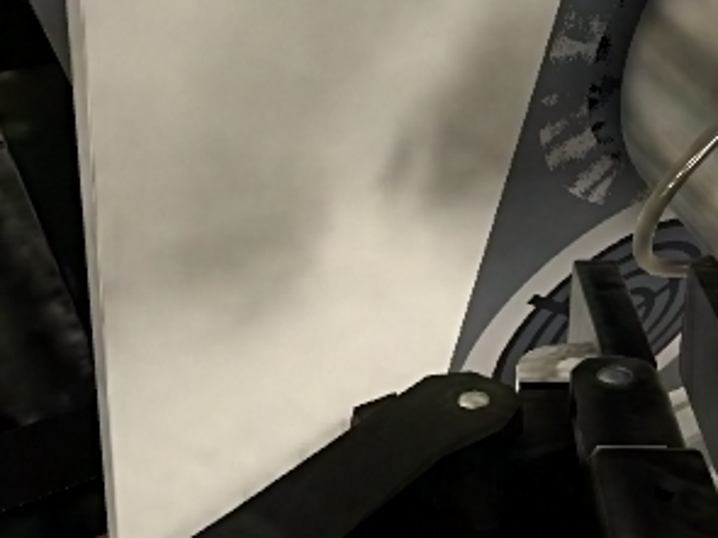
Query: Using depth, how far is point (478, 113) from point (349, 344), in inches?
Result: 2.7 in.
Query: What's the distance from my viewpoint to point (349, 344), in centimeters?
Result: 24.2 cm.
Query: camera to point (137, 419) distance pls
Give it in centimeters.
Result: 22.3 cm.
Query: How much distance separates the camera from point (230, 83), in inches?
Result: 6.6 in.
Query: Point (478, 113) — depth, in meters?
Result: 0.202 m.
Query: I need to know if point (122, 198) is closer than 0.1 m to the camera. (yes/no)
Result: No.
